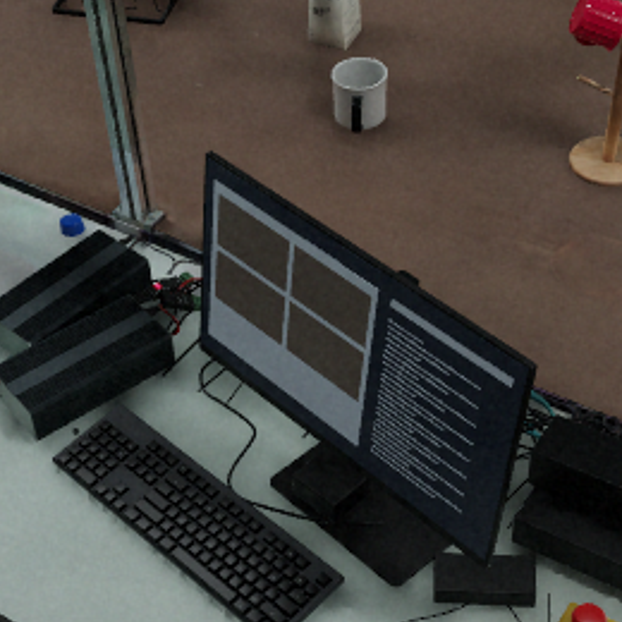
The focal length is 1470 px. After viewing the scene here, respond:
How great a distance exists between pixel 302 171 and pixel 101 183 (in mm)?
337

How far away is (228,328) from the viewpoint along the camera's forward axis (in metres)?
1.948

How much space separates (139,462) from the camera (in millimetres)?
1991

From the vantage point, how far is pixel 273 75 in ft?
8.741

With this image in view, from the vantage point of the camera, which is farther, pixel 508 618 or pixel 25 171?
pixel 25 171

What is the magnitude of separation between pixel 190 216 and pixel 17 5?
0.763 m

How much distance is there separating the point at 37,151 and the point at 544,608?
122.5 cm

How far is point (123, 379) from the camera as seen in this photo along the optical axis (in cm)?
209.5

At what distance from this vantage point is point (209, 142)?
252.8 centimetres

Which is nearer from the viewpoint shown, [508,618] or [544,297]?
[508,618]

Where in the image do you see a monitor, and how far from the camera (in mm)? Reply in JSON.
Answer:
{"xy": [424, 415], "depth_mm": 1714}

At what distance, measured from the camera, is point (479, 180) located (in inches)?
95.30

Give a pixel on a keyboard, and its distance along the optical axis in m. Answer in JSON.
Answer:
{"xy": [199, 520], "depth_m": 1.908}

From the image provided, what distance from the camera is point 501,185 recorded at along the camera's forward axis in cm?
240.9

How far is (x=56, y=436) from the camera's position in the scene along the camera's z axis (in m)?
2.059

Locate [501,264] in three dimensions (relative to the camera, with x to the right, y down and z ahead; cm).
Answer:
(29.0, -7.1, 227.0)

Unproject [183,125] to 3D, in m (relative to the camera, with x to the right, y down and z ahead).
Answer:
(-0.224, -0.323, 2.566)

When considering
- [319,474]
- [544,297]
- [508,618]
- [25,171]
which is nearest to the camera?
[508,618]

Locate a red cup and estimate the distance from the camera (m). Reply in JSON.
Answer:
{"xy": [584, 27], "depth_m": 2.232}

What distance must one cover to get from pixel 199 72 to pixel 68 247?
1.635 feet
